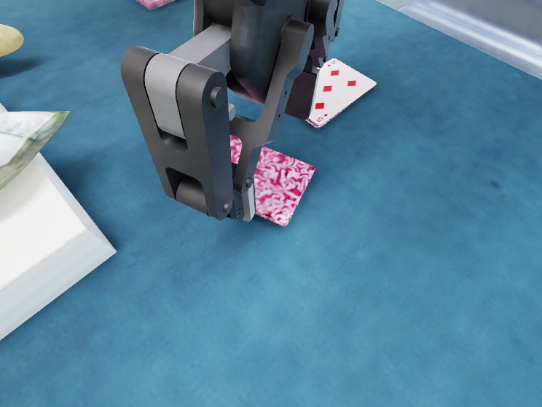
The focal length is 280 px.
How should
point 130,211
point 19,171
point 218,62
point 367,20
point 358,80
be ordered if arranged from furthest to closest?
point 367,20 → point 358,80 → point 130,211 → point 19,171 → point 218,62

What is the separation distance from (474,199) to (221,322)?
0.686 feet

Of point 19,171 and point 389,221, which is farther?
point 389,221

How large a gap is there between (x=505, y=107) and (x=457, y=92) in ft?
0.15

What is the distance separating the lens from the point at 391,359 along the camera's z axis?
161 millimetres

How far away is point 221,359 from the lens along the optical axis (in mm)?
158

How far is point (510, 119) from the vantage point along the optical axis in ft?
0.86

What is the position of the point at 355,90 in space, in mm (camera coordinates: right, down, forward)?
(82, -111, 271)

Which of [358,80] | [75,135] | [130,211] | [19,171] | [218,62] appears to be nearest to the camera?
[218,62]

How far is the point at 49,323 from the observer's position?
166mm

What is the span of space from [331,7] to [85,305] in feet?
0.68

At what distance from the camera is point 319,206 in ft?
0.69

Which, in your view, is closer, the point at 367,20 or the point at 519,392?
the point at 519,392

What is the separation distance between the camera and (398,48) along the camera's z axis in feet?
1.04

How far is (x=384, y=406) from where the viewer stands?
0.490 feet

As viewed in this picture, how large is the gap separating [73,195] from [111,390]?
5.47 inches

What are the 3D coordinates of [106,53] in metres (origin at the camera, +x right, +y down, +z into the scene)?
(-0.180, -0.165, 0.301)

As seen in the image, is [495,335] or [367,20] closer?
[495,335]

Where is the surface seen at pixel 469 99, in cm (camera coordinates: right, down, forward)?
(19.6, -10.2, 27.5)

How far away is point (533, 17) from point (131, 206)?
1.828ft

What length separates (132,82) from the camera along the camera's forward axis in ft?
0.23

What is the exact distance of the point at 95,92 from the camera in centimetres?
26.9

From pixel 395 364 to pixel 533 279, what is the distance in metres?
0.11
